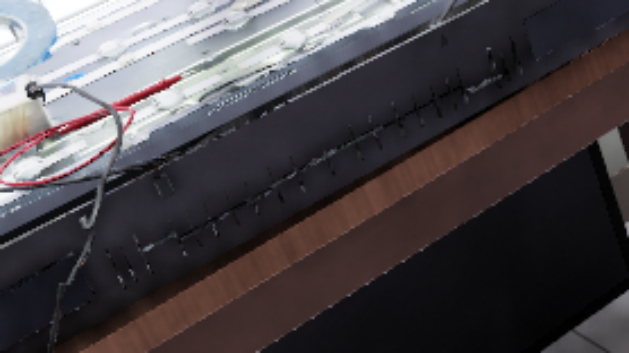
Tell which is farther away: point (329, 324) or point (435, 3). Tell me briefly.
Looks like point (329, 324).
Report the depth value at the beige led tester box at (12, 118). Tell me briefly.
About 94.4 centimeters from the camera.
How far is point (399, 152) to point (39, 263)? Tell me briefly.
roughly 24.4 centimeters
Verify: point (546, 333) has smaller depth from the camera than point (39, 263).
nope
